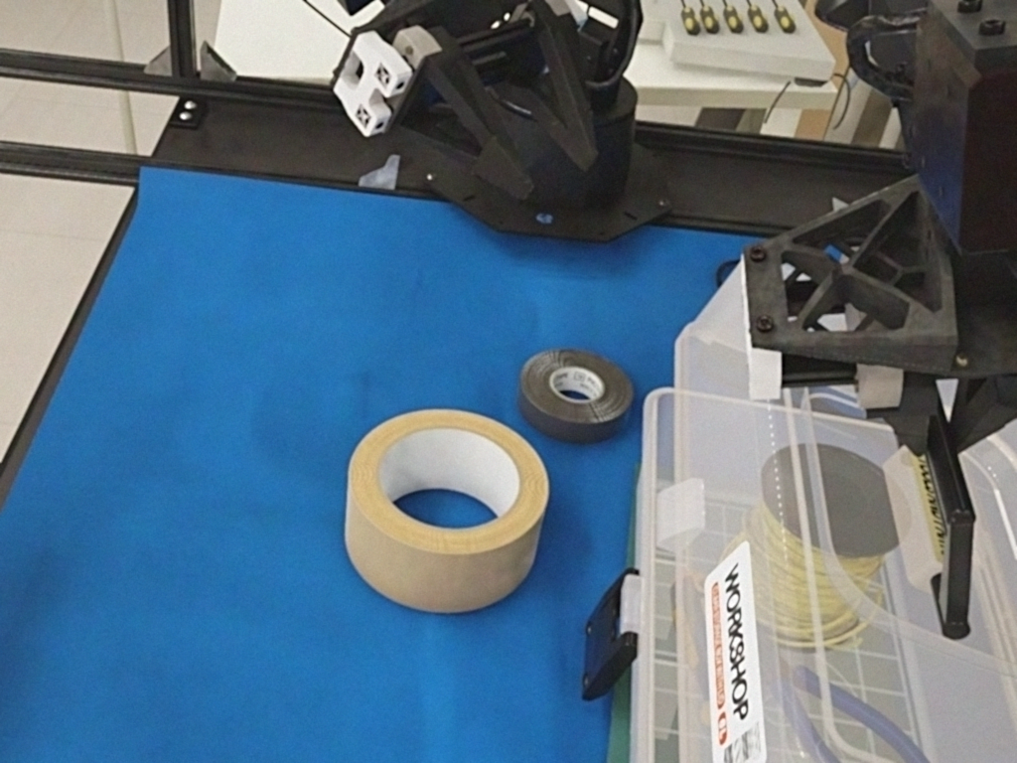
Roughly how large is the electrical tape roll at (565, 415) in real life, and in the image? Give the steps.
True size ≈ 7.5 cm
Endpoints: (518, 382), (629, 410)
Size in the image = √((629 − 518)² + (410 − 382)²) = 114 px
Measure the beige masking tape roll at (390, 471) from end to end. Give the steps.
True size ≈ 12.0 cm
Endpoints: (441, 611), (452, 410)
Size in the image = √((452 − 441)² + (611 − 410)²) = 201 px
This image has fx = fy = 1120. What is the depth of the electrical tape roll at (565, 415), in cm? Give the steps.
Depth = focal length × true size ÷ size in the image = 1120 × 7.5 ÷ 114 = 73.7 cm
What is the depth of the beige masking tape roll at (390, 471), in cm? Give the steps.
Depth = focal length × true size ÷ size in the image = 1120 × 12.0 ÷ 201 = 66.9 cm
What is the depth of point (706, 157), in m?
1.055
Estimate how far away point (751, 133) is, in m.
1.059
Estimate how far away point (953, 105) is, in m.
0.202
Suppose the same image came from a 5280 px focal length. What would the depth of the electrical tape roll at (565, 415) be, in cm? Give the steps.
Depth = focal length × true size ÷ size in the image = 5280 × 7.5 ÷ 114 = 347.4 cm
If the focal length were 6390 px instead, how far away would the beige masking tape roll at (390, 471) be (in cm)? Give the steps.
Depth = focal length × true size ÷ size in the image = 6390 × 12.0 ÷ 201 = 381.5 cm
